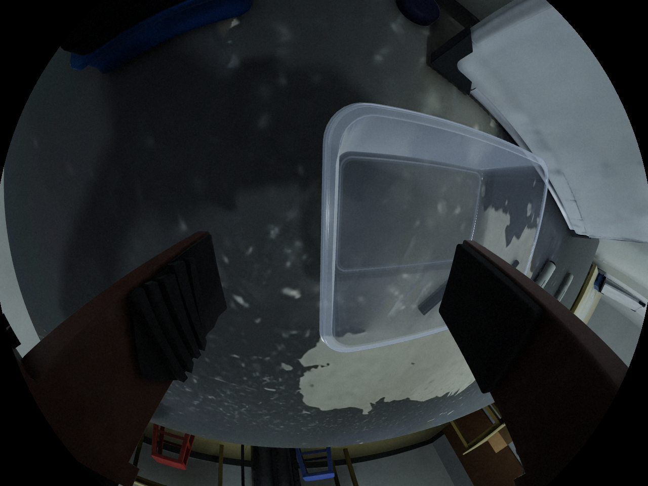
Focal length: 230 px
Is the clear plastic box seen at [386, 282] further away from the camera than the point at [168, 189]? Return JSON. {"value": true}
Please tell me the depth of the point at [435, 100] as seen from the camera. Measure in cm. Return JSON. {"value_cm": 12.5}
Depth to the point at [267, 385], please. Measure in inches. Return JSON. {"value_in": 7.5}
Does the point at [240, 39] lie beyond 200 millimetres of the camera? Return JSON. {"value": false}
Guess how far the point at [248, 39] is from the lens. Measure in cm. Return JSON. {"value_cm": 9.2}
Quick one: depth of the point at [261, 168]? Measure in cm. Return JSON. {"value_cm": 12.4}
